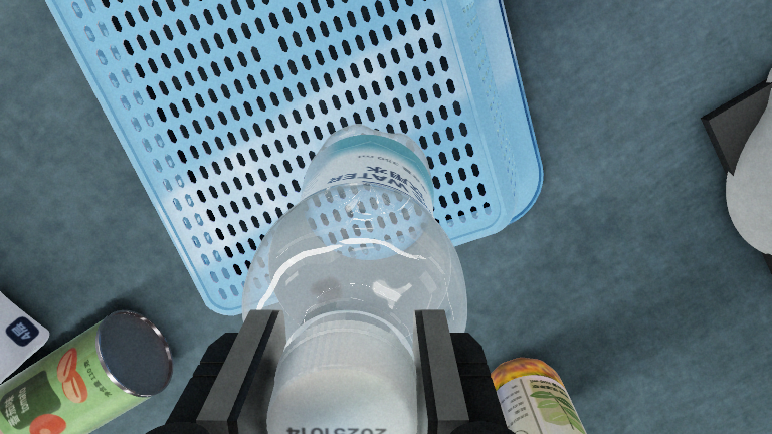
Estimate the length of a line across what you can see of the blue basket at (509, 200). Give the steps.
Real span: about 25.2 cm
Opposite edges: (129, 160), (518, 67)
Apparent span = sqrt((518 - 129)^2 + (160 - 67)^2) = 400 px
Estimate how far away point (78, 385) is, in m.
0.38
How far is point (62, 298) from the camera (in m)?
0.43
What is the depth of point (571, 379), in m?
0.46
